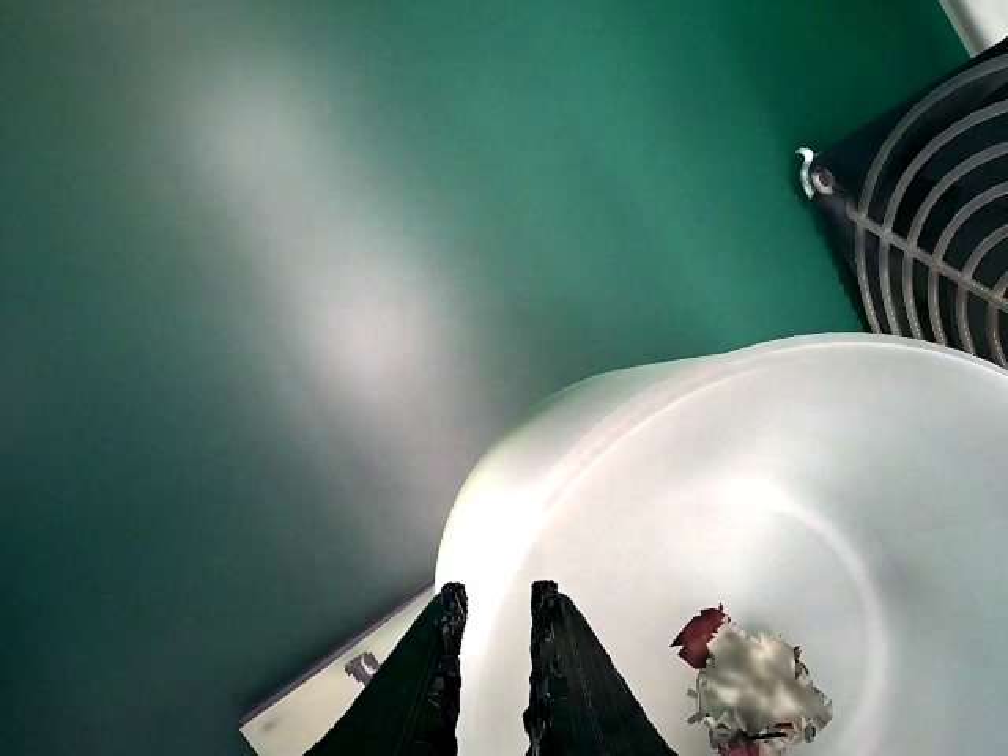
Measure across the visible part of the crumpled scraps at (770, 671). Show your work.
Actual size: about 1.6 cm
Opposite edges: (749, 735), (783, 634)
Apparent size = sqrt((783 - 749)^2 + (735 - 634)^2) = 107 px
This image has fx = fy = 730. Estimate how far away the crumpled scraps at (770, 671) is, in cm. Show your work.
Distance = focal length * actual size / apparent size = 730 * 1.6 / 107 = 10.9 cm
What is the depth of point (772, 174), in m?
0.193
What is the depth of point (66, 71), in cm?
17.3
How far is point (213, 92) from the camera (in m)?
0.177
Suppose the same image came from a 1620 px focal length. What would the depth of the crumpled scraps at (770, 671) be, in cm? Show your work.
Distance = focal length * actual size / apparent size = 1620 * 1.6 / 107 = 24.2 cm
